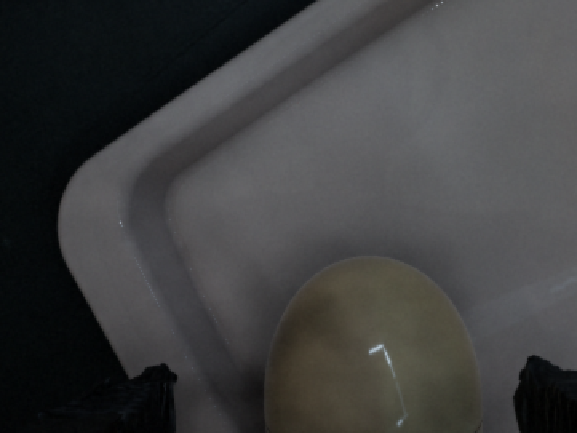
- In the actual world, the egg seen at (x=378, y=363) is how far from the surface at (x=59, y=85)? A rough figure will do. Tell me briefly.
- The distance is about 4 inches.
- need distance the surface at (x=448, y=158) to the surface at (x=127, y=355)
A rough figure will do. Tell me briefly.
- It's about 3 inches.
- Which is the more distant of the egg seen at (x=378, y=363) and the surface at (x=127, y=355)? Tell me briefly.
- It's the surface at (x=127, y=355).
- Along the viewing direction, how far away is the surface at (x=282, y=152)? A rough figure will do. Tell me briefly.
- Around 7 inches.
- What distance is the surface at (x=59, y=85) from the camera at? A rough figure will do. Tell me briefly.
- Approximately 7 inches.
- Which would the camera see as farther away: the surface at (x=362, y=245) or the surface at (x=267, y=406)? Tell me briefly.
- The surface at (x=362, y=245) is farther.
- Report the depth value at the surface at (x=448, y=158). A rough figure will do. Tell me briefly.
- That's 7 inches.
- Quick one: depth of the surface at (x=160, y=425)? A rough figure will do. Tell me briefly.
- Roughly 5 inches.
